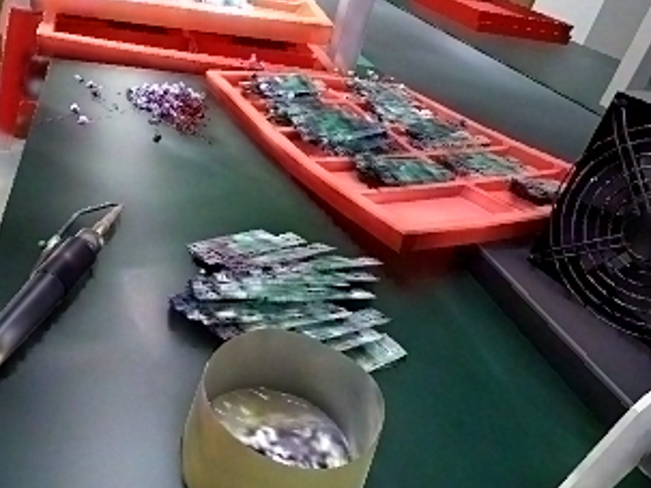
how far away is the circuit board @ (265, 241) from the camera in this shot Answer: 40.9 centimetres
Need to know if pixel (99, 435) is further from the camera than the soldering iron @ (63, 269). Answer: no
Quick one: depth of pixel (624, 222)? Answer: 38.8 centimetres
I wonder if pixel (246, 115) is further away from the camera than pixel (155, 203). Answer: yes
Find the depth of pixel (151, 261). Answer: 36.5 centimetres
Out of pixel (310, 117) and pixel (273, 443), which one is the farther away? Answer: pixel (310, 117)
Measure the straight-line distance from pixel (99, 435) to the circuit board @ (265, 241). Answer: 19.4 centimetres
